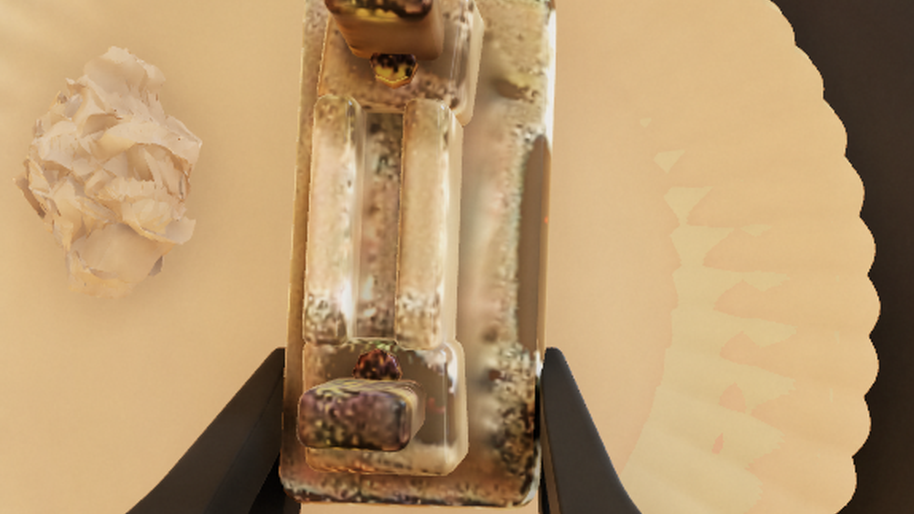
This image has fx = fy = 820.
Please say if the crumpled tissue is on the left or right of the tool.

left

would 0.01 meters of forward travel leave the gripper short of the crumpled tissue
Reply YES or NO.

YES

